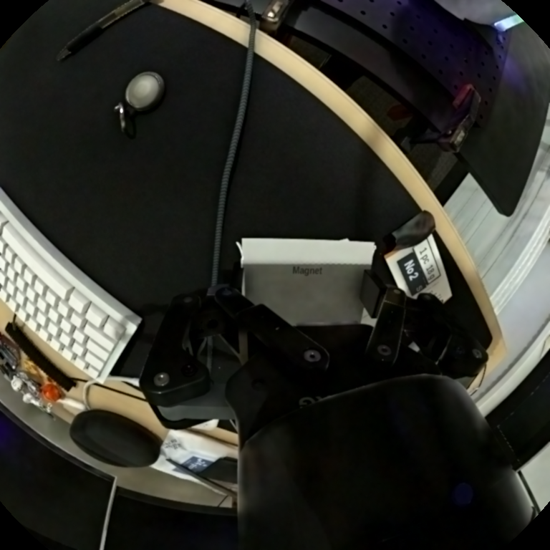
Prompt: What is the two-direction offset between the gripper axis and the braided cable @ <252, 16>, in millimeters? Leave out the unit. Positive means right and down.
Response: [-34, -204]

Prompt: In the wrist camera's image, what's the vertical gap between the round disc @ <153, 88> and the gripper's pointing direction, in millimeters? Leave out the unit. Positive means down.
Response: -142

Prompt: Teleop check — nudging the hand 65 millimeters forward, would it still be short of the round disc @ <153, 88>?
Response: No.

Prompt: you're the gripper. is the flat packaging less than 300 millimeters from your fingertips?
Response: Yes.

Prompt: If the gripper moves 19 millimeters in the direction it points, is it still short of the braided cable @ <252, 16>, or not?
Response: Yes.

Prompt: Along the approach direction, how far is the white keyboard @ <82, 319> past the fingertips, in millimeters? Leave out the unit.
Response: 7

Prompt: Should the jaws be shifted right to match up with the round disc @ <153, 88>?
Response: No.

